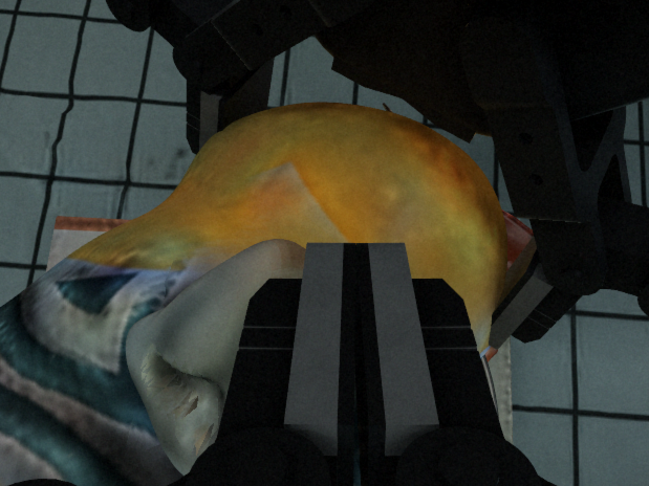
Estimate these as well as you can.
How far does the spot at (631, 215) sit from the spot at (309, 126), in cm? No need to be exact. Close to 7 centimetres.
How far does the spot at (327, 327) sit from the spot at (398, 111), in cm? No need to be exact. Close to 30 centimetres.
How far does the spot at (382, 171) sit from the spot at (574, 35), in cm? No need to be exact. Close to 5 centimetres.
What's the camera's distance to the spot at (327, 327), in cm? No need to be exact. I'd say 8 centimetres.
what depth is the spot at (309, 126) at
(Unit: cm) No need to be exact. The spot at (309, 126) sits about 16 centimetres away.
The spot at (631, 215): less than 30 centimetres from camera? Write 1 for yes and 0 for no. 1
